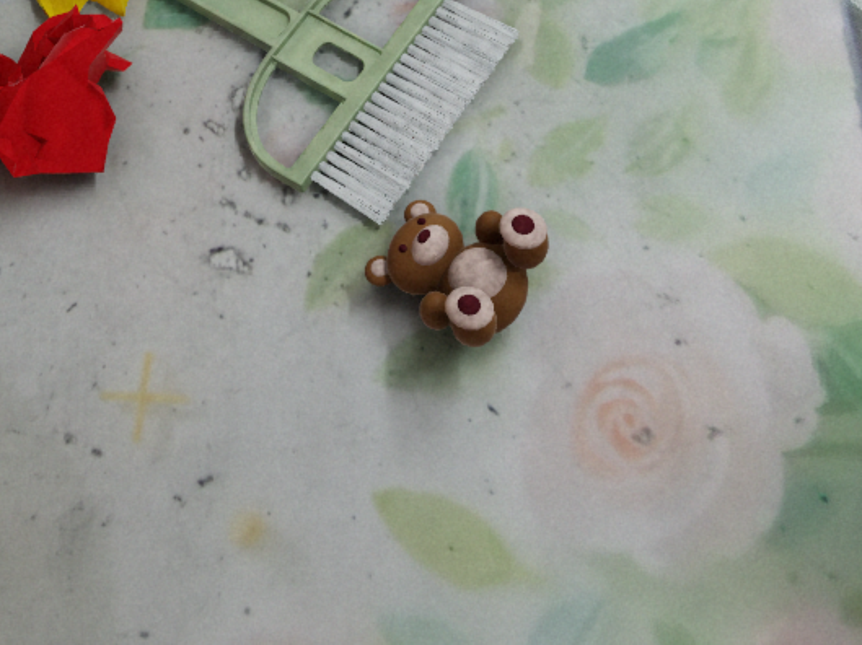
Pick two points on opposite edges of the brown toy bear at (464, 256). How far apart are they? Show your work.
True size ≈ 5.6 cm
Endpoints: (404, 214), (526, 300)
Apparent size = √((526 - 404)² + (300 - 214)²) = 149 px
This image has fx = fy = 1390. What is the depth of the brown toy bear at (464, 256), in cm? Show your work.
Distance from the camera = focal length · true size / apparent size = 1390 · 5.6 / 149 = 52.2 cm
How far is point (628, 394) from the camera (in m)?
0.494
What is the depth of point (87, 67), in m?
0.513
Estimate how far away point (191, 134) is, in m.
0.546
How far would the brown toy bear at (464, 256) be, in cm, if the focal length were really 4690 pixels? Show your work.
Distance from the camera = focal length · true size / apparent size = 4690 · 5.6 / 149 = 176.3 cm
